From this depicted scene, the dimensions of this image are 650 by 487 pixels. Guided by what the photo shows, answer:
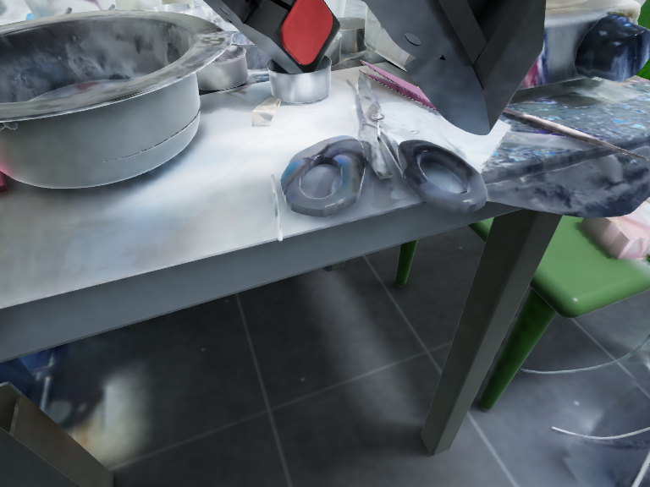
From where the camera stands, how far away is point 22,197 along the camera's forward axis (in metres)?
0.183

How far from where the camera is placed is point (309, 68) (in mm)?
243

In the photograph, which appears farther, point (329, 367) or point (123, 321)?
point (329, 367)

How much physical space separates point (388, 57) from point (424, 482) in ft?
1.810

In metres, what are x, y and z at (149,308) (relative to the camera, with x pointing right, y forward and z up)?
(-0.073, 0.164, -0.027)

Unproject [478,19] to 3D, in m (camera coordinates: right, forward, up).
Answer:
(0.049, 0.126, 0.072)

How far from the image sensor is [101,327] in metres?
0.161

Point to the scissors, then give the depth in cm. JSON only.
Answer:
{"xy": [341, 156], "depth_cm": 19.0}

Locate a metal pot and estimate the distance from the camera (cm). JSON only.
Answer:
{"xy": [78, 142], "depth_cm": 16.1}

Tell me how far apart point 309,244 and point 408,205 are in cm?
4.7

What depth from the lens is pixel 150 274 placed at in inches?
6.03

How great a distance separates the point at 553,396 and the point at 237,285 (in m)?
0.666

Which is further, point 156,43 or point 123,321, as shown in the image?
point 156,43

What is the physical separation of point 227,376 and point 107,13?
1.915 feet

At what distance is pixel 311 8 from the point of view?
22.1 cm

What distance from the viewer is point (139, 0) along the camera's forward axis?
14.97 inches

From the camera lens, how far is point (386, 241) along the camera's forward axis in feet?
0.633

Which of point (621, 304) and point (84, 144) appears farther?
point (621, 304)

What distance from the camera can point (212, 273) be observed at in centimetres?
16.5
